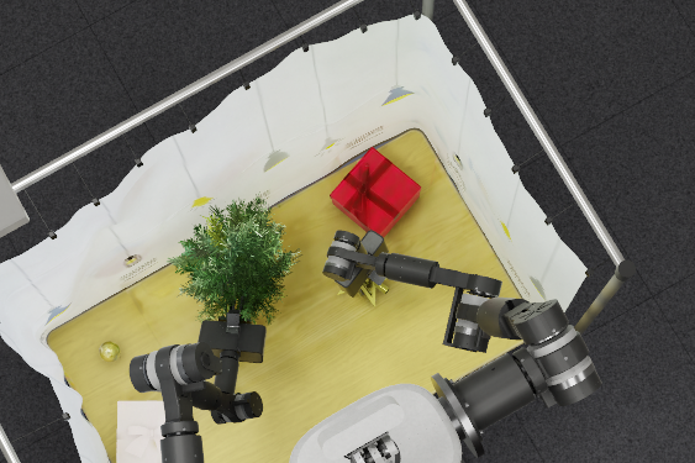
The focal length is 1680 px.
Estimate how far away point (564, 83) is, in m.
4.820
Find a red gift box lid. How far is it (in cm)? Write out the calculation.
Position in the image: (382, 196)
Edge pixels: (353, 217), (397, 167)
Span in the image = sqrt((397 - 353)^2 + (217 - 167)^2) = 67 px
Physical span: about 15.6 cm
Depth = focal length * physical span / span in the image = 1680 * 15.6 / 67 = 391.2 cm
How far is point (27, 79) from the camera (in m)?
4.902
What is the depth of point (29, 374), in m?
4.744
